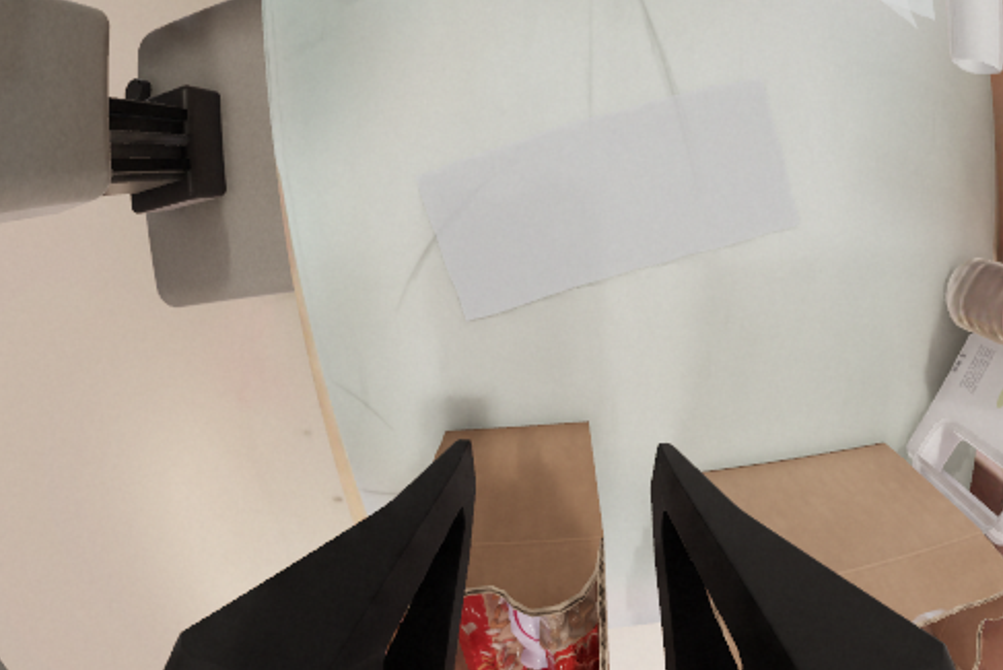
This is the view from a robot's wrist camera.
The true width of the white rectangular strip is 10.5 cm.
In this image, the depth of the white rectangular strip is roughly 33.6 cm.
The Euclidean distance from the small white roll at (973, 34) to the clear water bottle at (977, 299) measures 20.6 cm.
